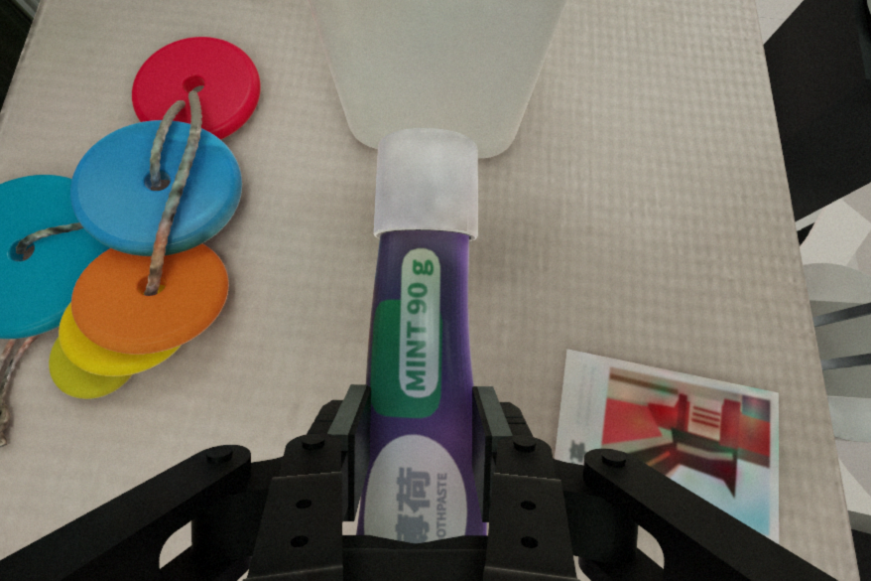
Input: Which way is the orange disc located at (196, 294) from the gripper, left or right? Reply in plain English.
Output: The side of the gripper that the orange disc located at (196, 294) is on is the left.
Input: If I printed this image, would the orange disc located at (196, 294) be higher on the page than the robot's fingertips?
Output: Yes.
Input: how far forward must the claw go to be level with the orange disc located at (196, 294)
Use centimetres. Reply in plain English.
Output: In the pointing direction, the distance still to close between the jaws and the orange disc located at (196, 294) is 17 cm.
